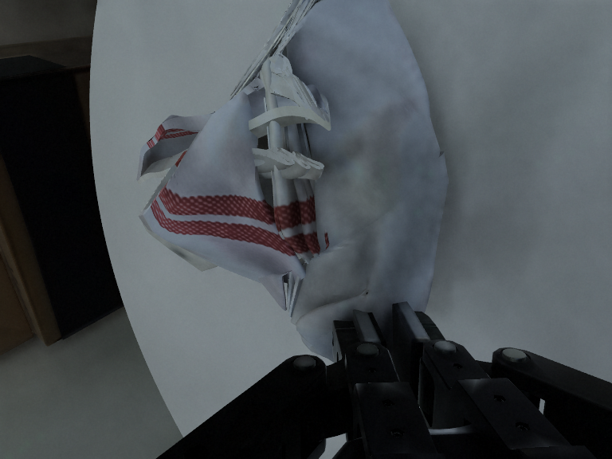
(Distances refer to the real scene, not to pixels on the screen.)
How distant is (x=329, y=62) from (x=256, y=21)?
0.387 ft

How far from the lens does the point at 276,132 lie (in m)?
0.15

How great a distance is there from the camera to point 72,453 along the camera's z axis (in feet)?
2.61

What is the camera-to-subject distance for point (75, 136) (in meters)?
0.83

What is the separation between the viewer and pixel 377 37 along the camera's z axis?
0.14m

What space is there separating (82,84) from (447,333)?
0.83 metres

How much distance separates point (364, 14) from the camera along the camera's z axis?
13.4 centimetres

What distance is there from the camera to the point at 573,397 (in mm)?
102

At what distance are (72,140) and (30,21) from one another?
457 millimetres

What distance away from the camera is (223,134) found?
0.16 metres

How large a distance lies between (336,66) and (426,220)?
0.203ft

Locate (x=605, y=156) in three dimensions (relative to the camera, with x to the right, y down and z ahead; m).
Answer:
(0.108, -0.026, 0.160)

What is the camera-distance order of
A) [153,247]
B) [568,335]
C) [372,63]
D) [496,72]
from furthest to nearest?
1. [153,247]
2. [568,335]
3. [496,72]
4. [372,63]

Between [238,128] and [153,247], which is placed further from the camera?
[153,247]

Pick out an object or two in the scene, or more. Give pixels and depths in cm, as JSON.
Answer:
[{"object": "kitchen towel", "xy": [333, 160], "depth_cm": 16.4}]

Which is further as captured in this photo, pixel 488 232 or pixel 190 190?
pixel 488 232

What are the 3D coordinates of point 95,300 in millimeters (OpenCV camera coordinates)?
(-476, 159, 995)

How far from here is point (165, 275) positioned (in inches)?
17.29
